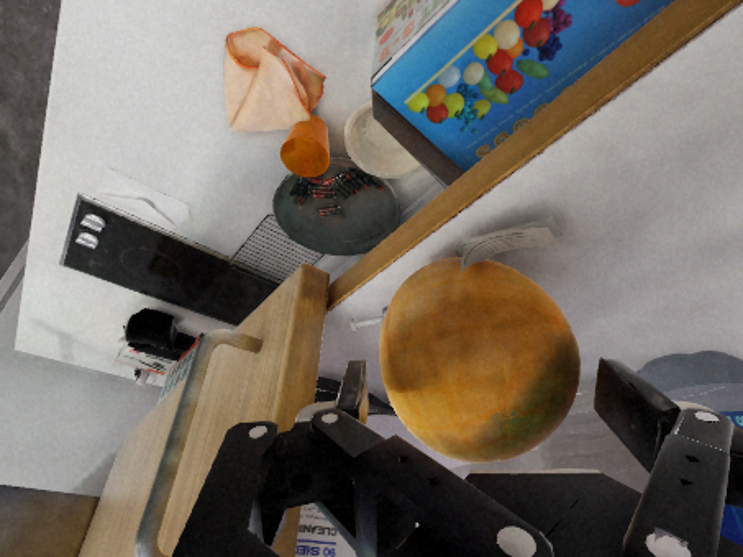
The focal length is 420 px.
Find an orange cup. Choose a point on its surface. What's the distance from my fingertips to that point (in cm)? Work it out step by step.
Where the fingertips would meet: pixel (473, 368), depth ≈ 17.1 cm
Orange cup: pixel (310, 149), depth ≈ 73.5 cm
Forward = object depth - fingertip depth = 73.5 - 17.1 = 56.4 cm
Right of the fingertips ≈ -16.3 cm
Down from the fingertips ≈ -27.6 cm
Straight-line distance = sqrt(forward^2 + right^2 + down^2) = sqrt(56.4^2 + (-16.3)^2 + (-27.6)^2) = 64.9 cm
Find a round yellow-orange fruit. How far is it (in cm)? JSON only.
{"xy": [469, 382], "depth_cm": 14.0}
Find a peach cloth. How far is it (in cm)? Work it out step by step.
Position in the image: (287, 94)
Edges: (223, 81), (322, 74)
Size in pixels = sqrt((322 - 223)^2 + (81 - 74)^2) = 99 px
True size ≈ 15.5 cm
Depth = focal length * true size / size in pixels = 420 * 15.5 / 99 = 65.8 cm
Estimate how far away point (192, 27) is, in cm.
59.6
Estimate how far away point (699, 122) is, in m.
0.134
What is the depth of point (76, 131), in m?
0.743
